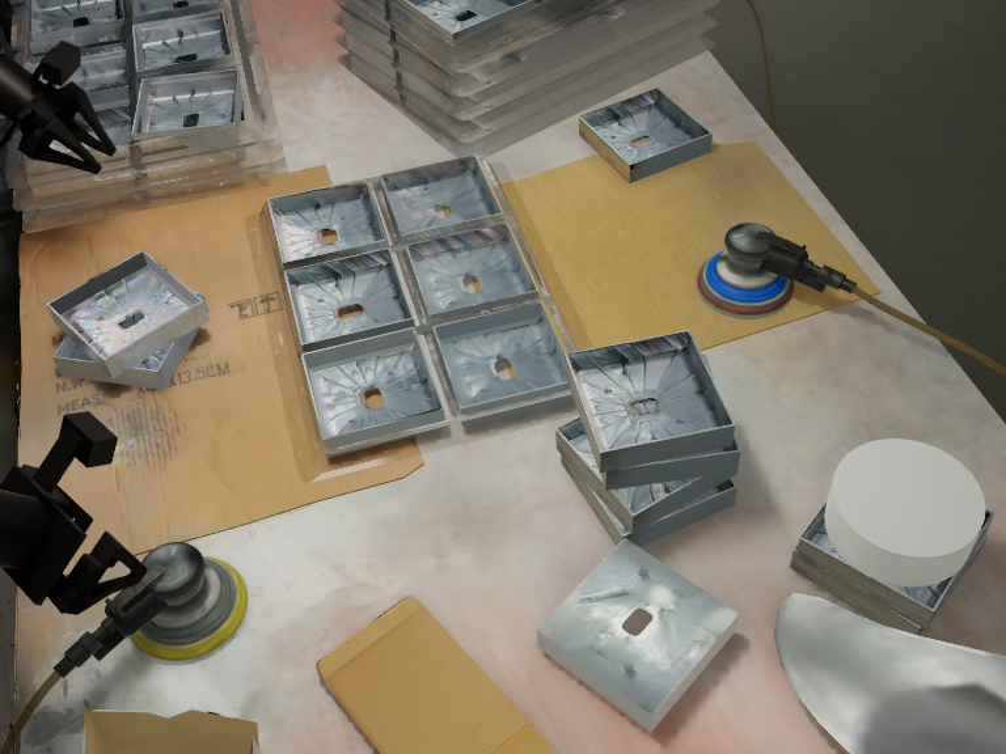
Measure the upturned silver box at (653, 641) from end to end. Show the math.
Real size ≈ 13.5 cm
Edges: (578, 585), (697, 675)
Size in the image = √((697 − 578)² + (675 − 585)²) = 149 px
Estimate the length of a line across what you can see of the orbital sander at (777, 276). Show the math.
Real size ≈ 9.6 cm
Edges: (758, 318), (794, 243)
Size in the image = √((794 − 758)² + (318 − 243)²) = 83 px
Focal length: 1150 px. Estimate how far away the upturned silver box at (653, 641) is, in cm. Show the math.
Depth = focal length × real size ÷ size in the image = 1150 × 13.5 ÷ 149 = 104.2 cm
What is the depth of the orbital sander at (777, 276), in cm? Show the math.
Depth = focal length × real size ÷ size in the image = 1150 × 9.6 ÷ 83 = 133.0 cm
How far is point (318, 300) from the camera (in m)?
1.381
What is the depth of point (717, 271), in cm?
136.5
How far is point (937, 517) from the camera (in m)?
1.011
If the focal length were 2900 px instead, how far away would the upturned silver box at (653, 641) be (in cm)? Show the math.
Depth = focal length × real size ÷ size in the image = 2900 × 13.5 ÷ 149 = 262.8 cm
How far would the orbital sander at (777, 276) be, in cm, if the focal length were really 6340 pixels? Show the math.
Depth = focal length × real size ÷ size in the image = 6340 × 9.6 ÷ 83 = 733.3 cm
